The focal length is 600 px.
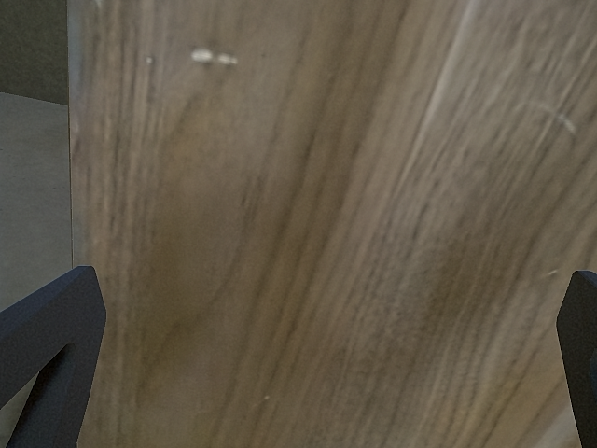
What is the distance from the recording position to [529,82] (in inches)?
6.90

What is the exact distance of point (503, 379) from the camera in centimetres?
25.5

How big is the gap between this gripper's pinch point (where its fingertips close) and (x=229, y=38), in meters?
0.090

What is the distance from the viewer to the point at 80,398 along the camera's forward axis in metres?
0.110

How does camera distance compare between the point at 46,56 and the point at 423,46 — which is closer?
the point at 423,46

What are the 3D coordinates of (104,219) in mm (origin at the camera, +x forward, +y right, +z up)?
(213, -69, 1)

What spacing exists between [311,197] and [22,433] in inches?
4.81

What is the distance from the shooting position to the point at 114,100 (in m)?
0.185

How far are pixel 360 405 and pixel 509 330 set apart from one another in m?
0.076

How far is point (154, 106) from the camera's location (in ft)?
0.609

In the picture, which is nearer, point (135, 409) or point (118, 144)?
point (118, 144)

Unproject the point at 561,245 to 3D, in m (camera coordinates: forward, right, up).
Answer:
(0.211, 0.092, -0.008)

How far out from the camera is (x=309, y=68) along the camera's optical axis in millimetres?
176

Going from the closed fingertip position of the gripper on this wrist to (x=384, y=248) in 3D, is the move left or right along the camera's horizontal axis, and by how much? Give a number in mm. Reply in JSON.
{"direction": "right", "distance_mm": 25}

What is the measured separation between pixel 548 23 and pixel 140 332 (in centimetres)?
18.6

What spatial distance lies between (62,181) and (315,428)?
81.3 centimetres

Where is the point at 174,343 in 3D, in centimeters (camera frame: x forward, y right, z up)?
(25.1, -5.2, -5.0)

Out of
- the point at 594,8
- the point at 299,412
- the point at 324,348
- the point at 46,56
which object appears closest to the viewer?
the point at 594,8

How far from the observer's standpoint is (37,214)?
2.968 feet

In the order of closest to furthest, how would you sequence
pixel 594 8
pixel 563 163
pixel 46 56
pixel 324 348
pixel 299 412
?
pixel 594 8 → pixel 563 163 → pixel 324 348 → pixel 299 412 → pixel 46 56

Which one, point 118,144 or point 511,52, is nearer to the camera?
point 511,52

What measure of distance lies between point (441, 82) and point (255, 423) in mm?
182

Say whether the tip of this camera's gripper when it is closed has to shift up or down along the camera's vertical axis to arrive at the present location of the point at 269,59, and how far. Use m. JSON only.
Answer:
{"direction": "up", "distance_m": 0.061}

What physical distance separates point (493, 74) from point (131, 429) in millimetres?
229

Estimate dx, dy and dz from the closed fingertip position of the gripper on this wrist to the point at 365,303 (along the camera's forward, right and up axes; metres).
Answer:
(0.116, 0.020, -0.017)

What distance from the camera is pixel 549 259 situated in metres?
0.215

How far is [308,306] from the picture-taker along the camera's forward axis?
23.4 centimetres
